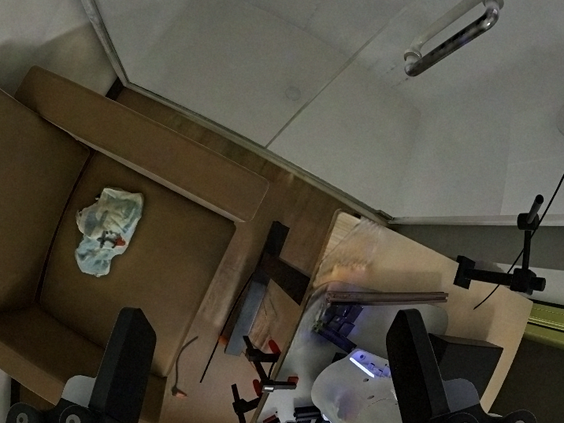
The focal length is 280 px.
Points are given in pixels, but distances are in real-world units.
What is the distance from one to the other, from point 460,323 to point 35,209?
4.111ft

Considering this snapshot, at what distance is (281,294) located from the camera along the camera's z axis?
4.319 ft

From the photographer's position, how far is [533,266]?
0.627 metres

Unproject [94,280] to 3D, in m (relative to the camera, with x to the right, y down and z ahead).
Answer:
(-0.556, 0.202, 0.692)

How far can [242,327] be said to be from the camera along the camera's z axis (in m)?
1.168

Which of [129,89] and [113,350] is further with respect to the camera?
[129,89]

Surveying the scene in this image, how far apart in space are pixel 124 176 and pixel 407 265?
0.806m

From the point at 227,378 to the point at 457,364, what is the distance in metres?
1.076

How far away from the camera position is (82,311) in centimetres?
68.2

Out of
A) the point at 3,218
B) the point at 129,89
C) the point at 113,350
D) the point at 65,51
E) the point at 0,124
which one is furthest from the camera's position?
the point at 129,89

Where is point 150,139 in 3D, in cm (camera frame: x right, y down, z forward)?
(-26.9, -14.8, 52.6)

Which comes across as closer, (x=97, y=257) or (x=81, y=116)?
(x=81, y=116)

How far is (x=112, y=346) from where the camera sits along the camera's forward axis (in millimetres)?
67

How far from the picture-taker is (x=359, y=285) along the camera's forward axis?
1.921ft

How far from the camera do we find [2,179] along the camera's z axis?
40.5cm

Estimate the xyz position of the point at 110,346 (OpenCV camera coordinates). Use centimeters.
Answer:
(-5.1, 4.1, 6.7)

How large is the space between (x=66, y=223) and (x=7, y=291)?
28.7 cm

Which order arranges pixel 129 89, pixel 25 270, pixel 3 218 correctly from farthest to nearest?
pixel 129 89 > pixel 25 270 > pixel 3 218

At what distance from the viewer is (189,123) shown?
121.7cm

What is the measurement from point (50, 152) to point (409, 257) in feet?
3.048

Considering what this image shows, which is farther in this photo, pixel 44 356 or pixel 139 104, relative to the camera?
pixel 139 104

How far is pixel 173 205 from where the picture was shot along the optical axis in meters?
0.761

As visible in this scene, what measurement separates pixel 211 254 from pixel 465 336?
2.725 ft
